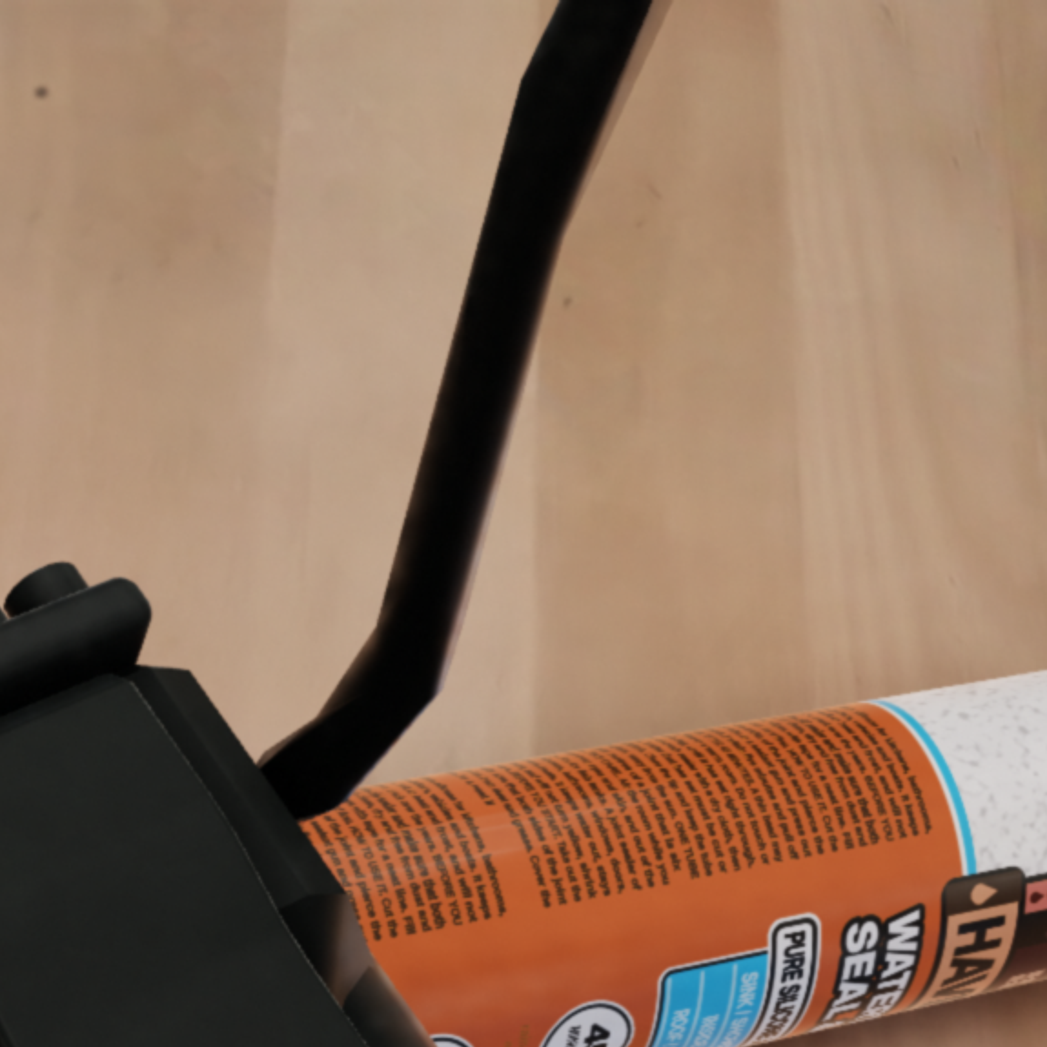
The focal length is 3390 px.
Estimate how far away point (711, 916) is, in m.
0.480
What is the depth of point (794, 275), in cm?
61.7
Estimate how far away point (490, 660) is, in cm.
54.6
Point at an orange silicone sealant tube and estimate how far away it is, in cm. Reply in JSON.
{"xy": [887, 820], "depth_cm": 49.6}
